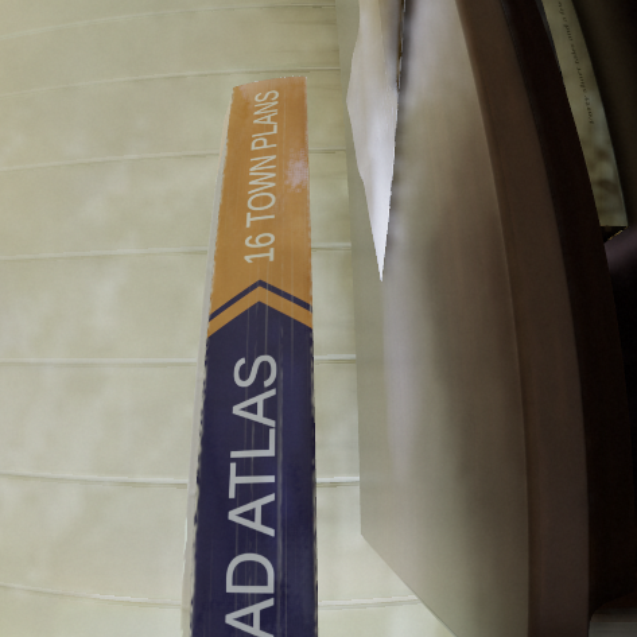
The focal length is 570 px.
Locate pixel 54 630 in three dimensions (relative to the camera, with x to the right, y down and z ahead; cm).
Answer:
(-18.4, 22.3, 32.7)

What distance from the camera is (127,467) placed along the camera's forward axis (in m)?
0.361

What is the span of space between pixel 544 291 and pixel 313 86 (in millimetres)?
406

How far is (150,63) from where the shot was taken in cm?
44.9

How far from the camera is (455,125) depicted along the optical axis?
12.2 cm

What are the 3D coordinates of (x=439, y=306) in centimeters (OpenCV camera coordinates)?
(3.1, -0.3, 14.4)

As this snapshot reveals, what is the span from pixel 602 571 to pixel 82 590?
36.4cm

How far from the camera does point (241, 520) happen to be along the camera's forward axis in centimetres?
10.4

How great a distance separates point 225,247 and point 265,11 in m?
0.424

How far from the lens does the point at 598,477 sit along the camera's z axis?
0.081 meters

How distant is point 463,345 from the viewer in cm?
12.3

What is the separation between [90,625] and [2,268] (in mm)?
277

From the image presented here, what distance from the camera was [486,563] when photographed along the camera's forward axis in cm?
10.2

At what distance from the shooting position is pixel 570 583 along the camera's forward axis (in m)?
0.075

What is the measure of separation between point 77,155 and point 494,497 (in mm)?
431

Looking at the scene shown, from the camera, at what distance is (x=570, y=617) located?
74mm

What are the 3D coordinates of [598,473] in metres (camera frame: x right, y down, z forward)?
(0.045, 0.025, 0.081)

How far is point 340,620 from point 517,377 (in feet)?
1.029
